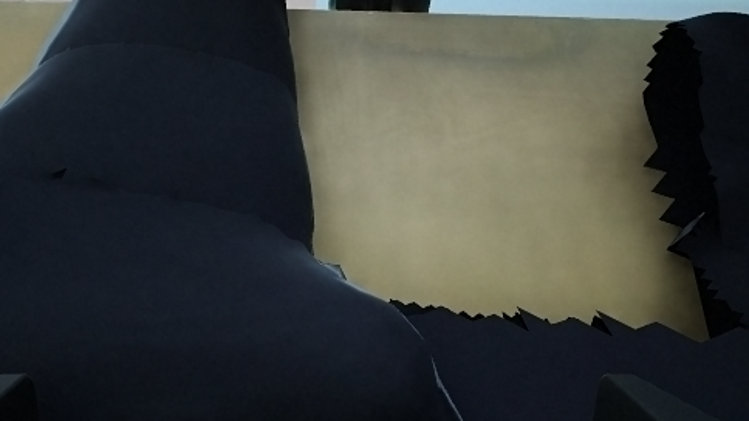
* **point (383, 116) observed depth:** 25 centimeters
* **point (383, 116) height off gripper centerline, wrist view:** up: 1 centimeter
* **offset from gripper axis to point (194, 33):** left: 5 centimeters, up: 5 centimeters
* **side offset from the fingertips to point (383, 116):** right: 3 centimeters
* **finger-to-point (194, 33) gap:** 18 centimeters
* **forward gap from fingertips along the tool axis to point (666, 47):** 18 centimeters
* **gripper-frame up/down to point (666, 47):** up: 4 centimeters
